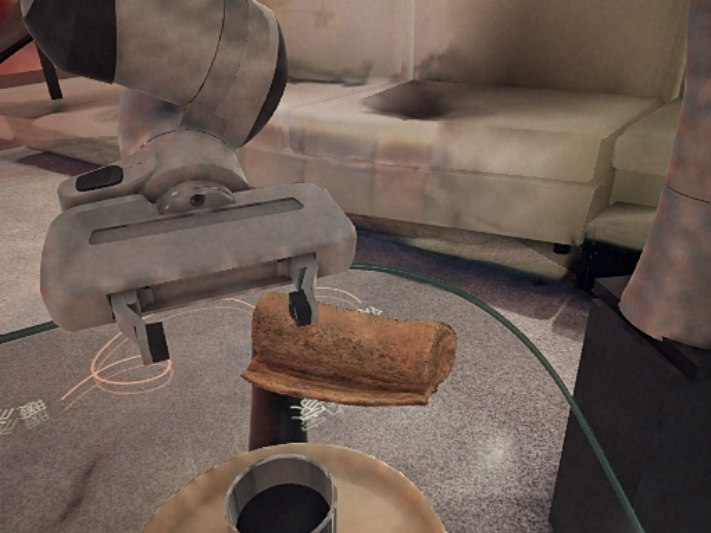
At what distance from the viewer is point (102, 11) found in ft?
1.090

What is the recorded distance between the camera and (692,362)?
1.602 ft

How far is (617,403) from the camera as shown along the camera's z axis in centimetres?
59.3

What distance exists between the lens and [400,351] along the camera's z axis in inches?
18.16

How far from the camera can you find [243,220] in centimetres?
37.4

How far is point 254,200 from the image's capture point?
0.390 m

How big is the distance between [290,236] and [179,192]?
8.3 centimetres

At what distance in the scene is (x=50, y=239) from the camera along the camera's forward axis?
33.5 centimetres

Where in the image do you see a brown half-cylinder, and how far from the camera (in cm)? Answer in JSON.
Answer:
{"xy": [332, 364], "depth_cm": 49.6}

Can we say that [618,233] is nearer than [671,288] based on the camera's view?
No

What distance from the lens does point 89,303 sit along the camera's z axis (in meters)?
0.322

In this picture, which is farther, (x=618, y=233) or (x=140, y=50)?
(x=618, y=233)

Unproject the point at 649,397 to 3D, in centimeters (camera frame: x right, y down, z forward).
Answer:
(29.2, 13.1, 53.8)

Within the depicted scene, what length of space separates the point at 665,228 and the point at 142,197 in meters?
0.464

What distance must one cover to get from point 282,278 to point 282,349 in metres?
0.152

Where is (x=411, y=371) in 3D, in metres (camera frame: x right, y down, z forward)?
(0.048, 0.089, 0.460)

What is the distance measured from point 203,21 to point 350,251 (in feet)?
0.611

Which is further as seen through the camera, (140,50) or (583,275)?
(583,275)
